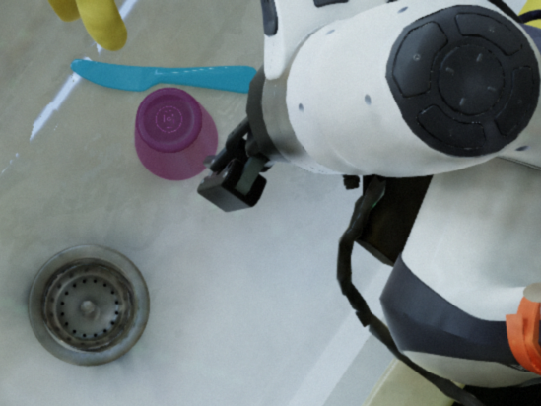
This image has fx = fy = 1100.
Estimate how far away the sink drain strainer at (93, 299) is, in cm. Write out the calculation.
True size ≈ 8.1 cm
Opposite edges: (56, 337), (118, 276)
Size in the image = √((118 - 56)² + (337 - 276)²) = 87 px
Distance = focal length × true size / size in the image = 1100 × 8.1 / 87 = 102.4 cm
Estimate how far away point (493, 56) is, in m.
0.494
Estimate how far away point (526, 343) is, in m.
0.487
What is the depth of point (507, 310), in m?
0.511
